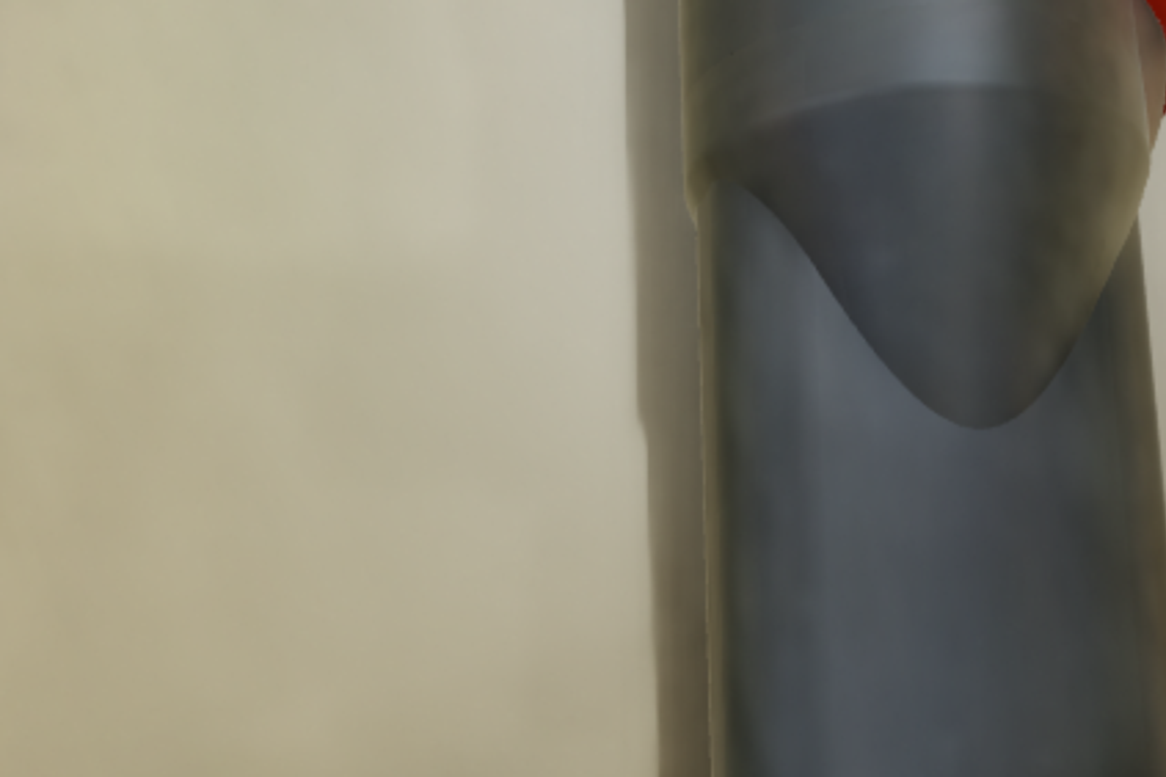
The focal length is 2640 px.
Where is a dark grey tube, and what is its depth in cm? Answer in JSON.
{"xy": [905, 144], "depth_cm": 18.0}
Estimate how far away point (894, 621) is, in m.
0.17
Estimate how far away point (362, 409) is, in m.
0.21
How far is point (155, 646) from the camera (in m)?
0.20
